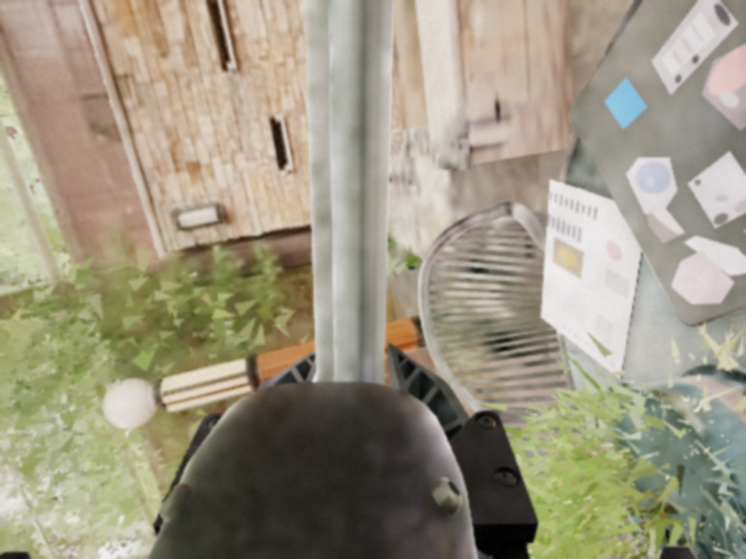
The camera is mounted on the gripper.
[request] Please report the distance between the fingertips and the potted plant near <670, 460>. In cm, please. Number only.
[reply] 33.3
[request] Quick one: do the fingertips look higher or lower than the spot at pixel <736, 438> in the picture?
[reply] higher
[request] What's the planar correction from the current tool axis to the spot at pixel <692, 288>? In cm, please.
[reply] right: 27.4 and down: 7.2
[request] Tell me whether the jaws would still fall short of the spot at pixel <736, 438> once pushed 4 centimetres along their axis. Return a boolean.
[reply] true
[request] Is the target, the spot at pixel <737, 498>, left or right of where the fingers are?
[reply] right
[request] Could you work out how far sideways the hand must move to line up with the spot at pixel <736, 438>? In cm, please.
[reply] right: 25.4
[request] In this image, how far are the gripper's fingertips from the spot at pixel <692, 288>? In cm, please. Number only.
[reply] 34.1
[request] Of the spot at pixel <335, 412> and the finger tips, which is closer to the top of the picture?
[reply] the finger tips
